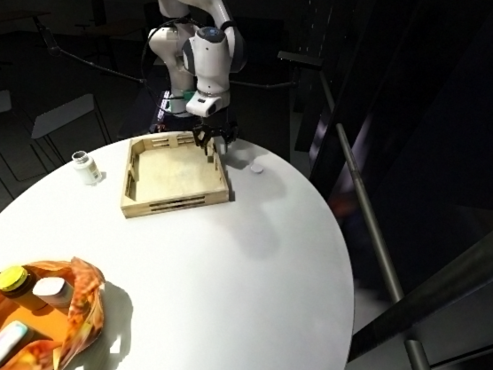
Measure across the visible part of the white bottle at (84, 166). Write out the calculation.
True size ~ 10.6 cm
Edge pixels: (77, 151), (93, 184)
Apparent size = sqrt((93 - 77)**2 + (184 - 151)**2) = 37 px
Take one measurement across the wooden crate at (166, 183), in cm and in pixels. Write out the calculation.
True size ~ 28.3 cm
Edge pixels: (124, 179), (221, 164)
Apparent size = sqrt((221 - 124)**2 + (179 - 164)**2) = 98 px
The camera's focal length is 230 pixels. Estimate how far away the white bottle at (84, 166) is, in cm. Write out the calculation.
Depth = focal length * true size / apparent size = 230 * 10.6 / 37 = 65.9 cm
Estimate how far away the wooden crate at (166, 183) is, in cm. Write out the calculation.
Depth = focal length * true size / apparent size = 230 * 28.3 / 98 = 66.4 cm
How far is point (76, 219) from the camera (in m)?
0.61
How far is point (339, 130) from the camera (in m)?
1.29
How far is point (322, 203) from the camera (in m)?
0.67
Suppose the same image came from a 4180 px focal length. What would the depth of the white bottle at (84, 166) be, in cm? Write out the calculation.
Depth = focal length * true size / apparent size = 4180 * 10.6 / 37 = 1197.5 cm
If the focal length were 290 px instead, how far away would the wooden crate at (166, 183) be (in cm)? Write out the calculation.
Depth = focal length * true size / apparent size = 290 * 28.3 / 98 = 83.7 cm
